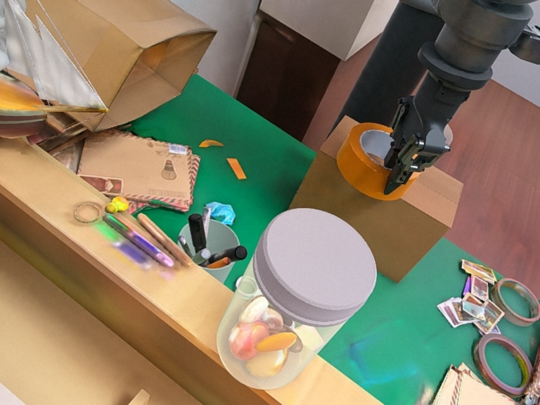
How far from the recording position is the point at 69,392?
1.862 feet

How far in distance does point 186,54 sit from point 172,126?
0.462 ft

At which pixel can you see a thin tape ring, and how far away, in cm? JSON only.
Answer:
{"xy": [531, 297], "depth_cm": 84.2}

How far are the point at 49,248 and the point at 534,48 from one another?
60.1cm

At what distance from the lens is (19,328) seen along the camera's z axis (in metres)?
0.599

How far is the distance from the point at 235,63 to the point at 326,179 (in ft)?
3.975

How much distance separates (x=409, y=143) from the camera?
1.754ft

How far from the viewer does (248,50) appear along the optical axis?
1.792 metres

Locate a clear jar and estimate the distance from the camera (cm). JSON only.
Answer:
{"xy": [250, 353], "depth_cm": 36.0}

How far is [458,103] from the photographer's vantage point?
1.621ft

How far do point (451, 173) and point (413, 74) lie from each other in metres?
1.546

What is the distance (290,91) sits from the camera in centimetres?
178.9

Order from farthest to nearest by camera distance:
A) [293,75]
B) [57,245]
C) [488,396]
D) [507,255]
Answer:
[507,255], [293,75], [488,396], [57,245]

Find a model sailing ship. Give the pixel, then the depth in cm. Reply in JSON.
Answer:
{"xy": [74, 91], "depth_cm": 39.7}

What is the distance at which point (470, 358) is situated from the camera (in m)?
0.729

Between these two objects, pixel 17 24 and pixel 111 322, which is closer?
pixel 17 24

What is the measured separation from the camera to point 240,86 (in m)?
1.899

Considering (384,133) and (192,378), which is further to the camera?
(384,133)

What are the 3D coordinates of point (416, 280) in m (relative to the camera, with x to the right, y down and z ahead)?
(0.252, 0.135, 0.803)

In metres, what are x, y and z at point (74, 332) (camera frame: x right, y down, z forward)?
(-0.257, 0.172, 0.616)
